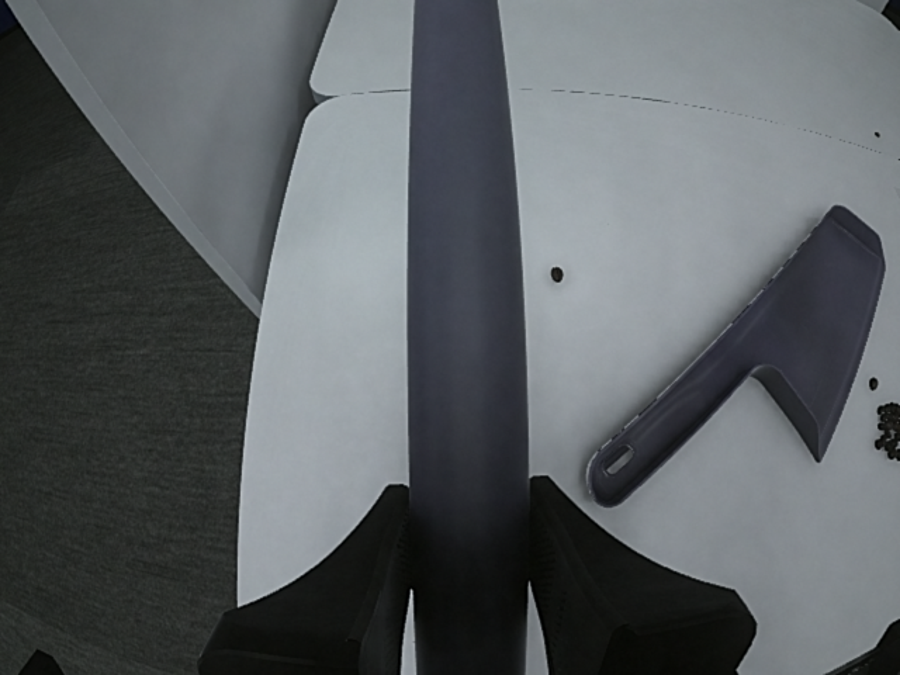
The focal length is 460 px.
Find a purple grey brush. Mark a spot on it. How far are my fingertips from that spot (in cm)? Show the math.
Where the fingertips would meet: pixel (468, 508), depth ≈ 11.9 cm
Purple grey brush: pixel (473, 474), depth ≈ 9.4 cm
Ahead = object depth − fingertip depth = 9.4 − 11.9 = -2.5 cm
Right of the fingertips ≈ 0.0 cm
Down from the fingertips ≈ -1.7 cm
Total distance = √(ahead² + right² + down²) = √((-2.5)² + 0.0² + (-1.7)²) = 3.0 cm
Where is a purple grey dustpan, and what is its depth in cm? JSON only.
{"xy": [833, 290], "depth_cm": 27.8}
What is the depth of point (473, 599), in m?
0.089
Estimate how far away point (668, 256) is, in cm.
29.7
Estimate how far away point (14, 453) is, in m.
0.974
